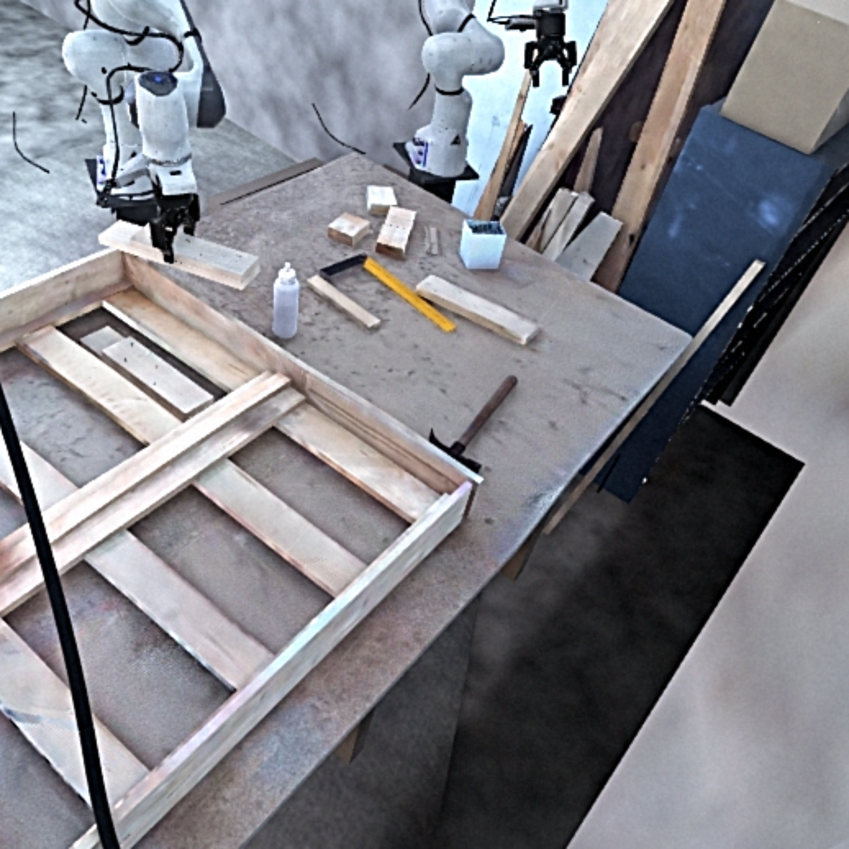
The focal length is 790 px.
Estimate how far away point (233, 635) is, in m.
1.28
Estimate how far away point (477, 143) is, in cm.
300.2
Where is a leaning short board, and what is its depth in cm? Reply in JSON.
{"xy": [602, 233], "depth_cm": 265.1}
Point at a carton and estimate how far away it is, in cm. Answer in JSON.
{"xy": [790, 59], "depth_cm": 186.5}
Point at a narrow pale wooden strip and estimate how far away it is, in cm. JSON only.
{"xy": [323, 286], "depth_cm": 200.7}
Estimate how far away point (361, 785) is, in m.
2.20
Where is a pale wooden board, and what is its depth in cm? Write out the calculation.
Position in the image: (476, 313)
Edges: (421, 283), (534, 335)
Apparent size = sqrt((534 - 421)^2 + (335 - 283)^2) = 124 px
Real size: about 32.4 cm
Distance = focal length * real size / apparent size = 790 * 32.4 / 124 = 206.4 cm
